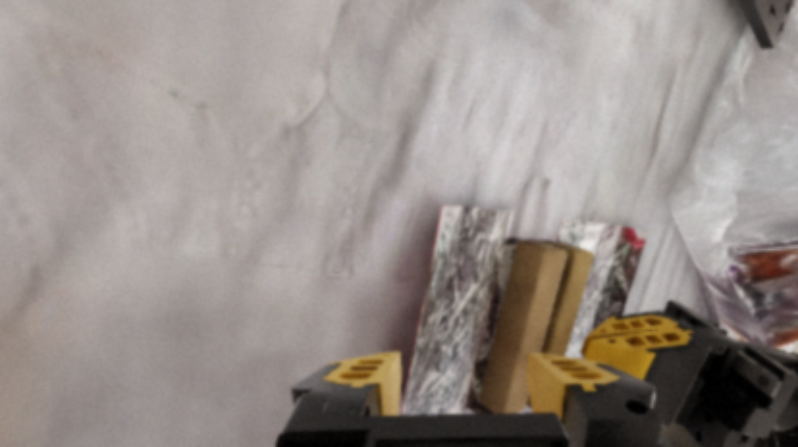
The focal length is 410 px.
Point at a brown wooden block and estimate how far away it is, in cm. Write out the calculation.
Location: (511, 330)
Edge pixels: (497, 322), (545, 334)
Span in pixels = √((545 - 497)² + (334 - 322)²) = 49 px
Physical span ≈ 3.2 cm
Depth = focal length × physical span / span in pixels = 410 × 3.2 / 49 = 26.8 cm
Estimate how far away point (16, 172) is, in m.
0.12
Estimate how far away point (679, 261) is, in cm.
45.3
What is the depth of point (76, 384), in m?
0.14
